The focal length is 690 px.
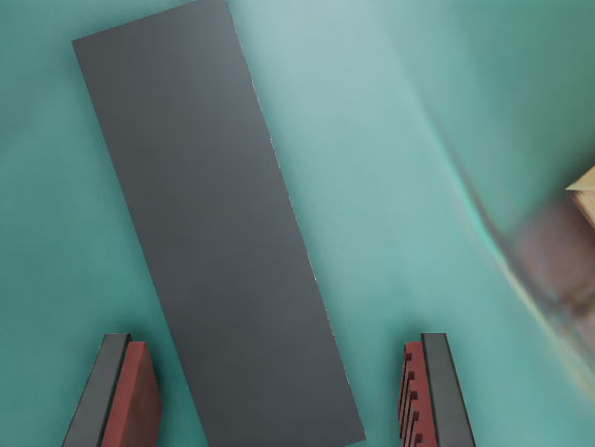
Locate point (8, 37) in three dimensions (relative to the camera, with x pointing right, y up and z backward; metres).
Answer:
(-0.057, 0.037, -0.139)

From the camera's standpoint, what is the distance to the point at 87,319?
0.470 ft

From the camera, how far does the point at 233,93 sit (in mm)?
135

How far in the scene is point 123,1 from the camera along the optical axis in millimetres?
138

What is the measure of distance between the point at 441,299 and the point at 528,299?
0.018 m

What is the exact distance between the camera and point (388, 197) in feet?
0.458

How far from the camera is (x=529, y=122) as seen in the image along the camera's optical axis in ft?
0.452

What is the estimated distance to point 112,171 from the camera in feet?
0.462

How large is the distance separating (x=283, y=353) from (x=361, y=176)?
3.9 centimetres

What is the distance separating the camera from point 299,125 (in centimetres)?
13.9

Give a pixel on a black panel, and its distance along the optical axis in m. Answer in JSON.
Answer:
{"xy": [251, 251], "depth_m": 0.138}

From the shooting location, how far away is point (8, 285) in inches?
5.63

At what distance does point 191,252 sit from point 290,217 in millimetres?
21

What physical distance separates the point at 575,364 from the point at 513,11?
0.073 meters

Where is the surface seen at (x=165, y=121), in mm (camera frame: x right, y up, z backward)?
(-26, 20, -136)
